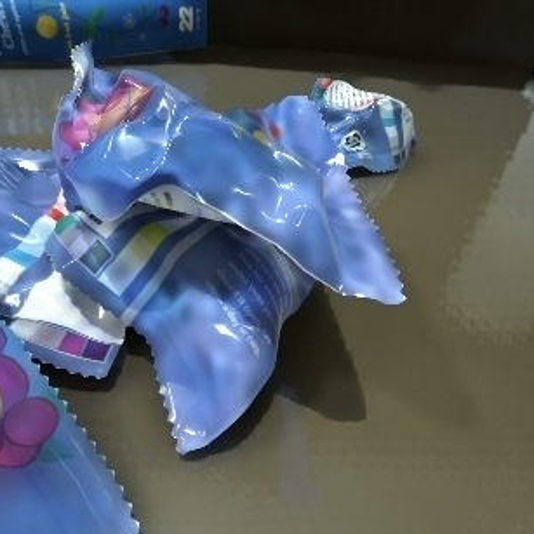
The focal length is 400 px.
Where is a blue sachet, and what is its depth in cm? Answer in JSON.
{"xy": [261, 167], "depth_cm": 6.6}
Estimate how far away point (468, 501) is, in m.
0.070
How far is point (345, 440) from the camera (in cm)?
7.8
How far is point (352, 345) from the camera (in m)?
0.099
